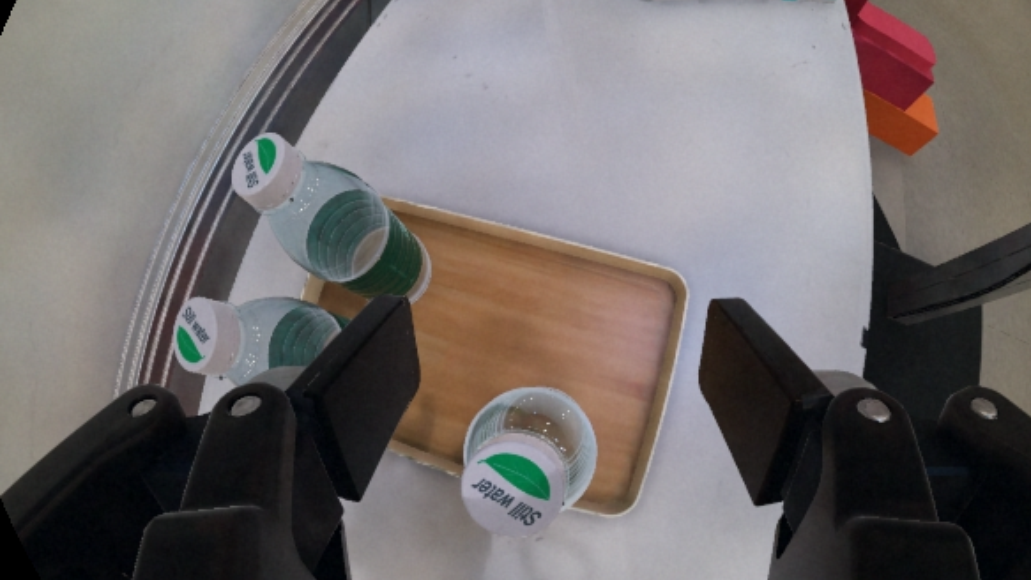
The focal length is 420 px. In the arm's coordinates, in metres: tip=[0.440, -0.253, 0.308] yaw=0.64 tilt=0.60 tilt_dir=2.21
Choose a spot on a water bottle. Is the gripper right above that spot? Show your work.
Water bottle: pixel (358, 259)
Going straight down, the gripper lands at: (563, 368)
Gap right in the picture ≈ -0.111 m
Gap up in the picture ≈ 0.049 m
Picture right, in the arm's axes = (cos(yaw), sin(yaw)) = (cos(0.64), sin(0.64)) = (0.802, 0.597)
Picture up, in the arm's axes = (-sin(yaw), cos(yaw)) = (-0.597, 0.802)
Move = gap right × picture right + gap up × picture up = -0.111 × (0.802, 0.597) + 0.049 × (-0.597, 0.802) = (-0.118, -0.027) m
New position = tip + move = (0.440, -0.253) + (-0.118, -0.027) = (0.322, -0.280) m
Distance to move = √((-0.118)² + (-0.027)²) = 0.121 m
Lined up (within 0.02 m)? 0.121 ≥ 0.02, so no
